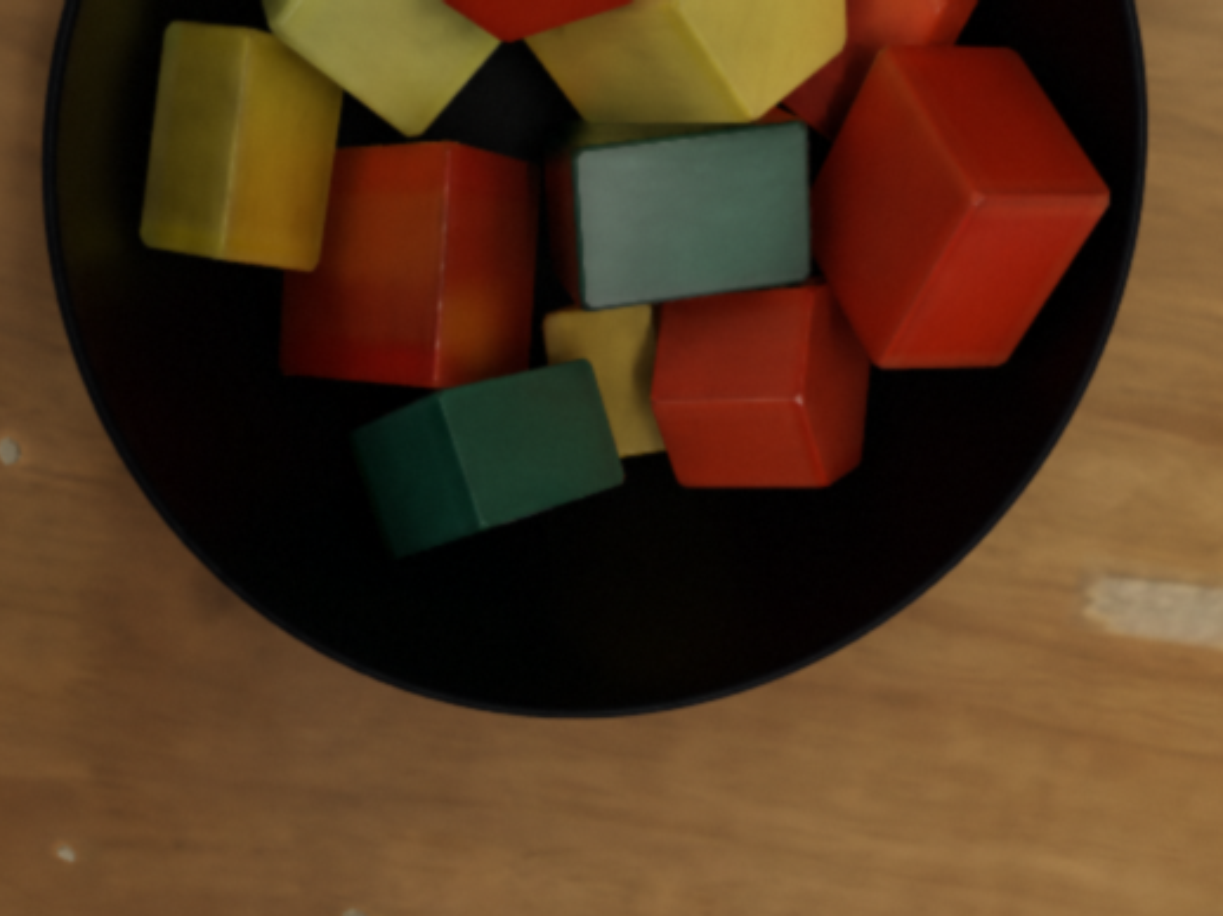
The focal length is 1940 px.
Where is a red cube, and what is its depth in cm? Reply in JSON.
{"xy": [419, 305], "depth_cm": 32.2}
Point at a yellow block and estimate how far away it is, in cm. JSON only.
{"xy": [251, 199], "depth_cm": 31.9}
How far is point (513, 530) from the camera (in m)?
0.367
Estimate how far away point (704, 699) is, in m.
0.330
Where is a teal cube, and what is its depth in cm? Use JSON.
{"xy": [605, 227], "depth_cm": 32.4}
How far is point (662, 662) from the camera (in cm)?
33.9
